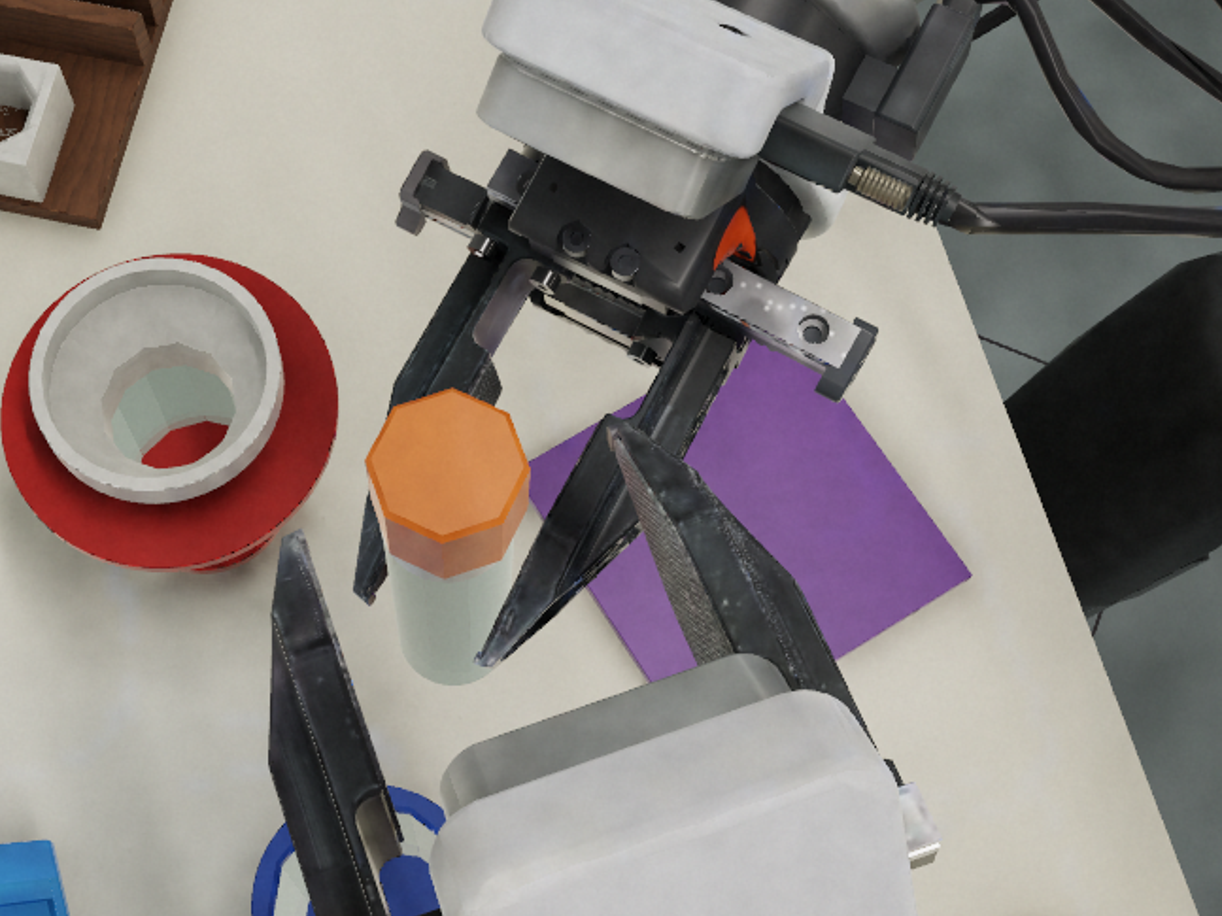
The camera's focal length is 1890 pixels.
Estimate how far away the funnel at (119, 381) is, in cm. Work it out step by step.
Real size ≈ 6.4 cm
Endpoints: (28, 381), (282, 381)
Apparent size = 282 - 28 = 254 px
Depth = focal length * real size / apparent size = 1890 * 6.4 / 254 = 47.6 cm
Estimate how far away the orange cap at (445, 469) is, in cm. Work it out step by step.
Real size ≈ 3.1 cm
Endpoints: (422, 398), (479, 568)
Apparent size = sqrt((479 - 422)^2 + (568 - 398)^2) = 179 px
Depth = focal length * real size / apparent size = 1890 * 3.1 / 179 = 32.7 cm
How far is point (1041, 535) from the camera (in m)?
0.563
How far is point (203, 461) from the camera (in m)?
0.494
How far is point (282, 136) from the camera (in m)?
0.612
